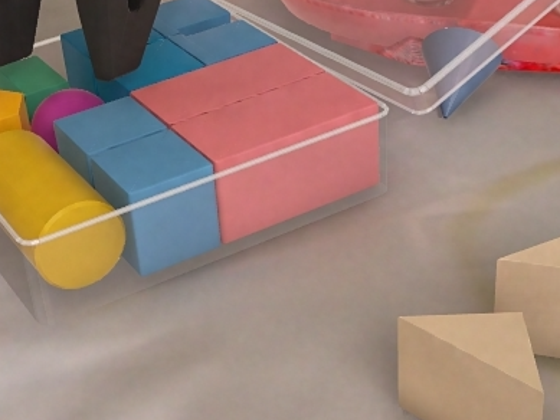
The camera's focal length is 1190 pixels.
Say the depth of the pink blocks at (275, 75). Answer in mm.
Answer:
268mm
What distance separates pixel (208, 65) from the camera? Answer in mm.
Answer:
276mm
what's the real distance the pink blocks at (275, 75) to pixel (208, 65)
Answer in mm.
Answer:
18mm
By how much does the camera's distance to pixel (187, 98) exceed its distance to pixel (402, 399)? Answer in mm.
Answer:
57mm
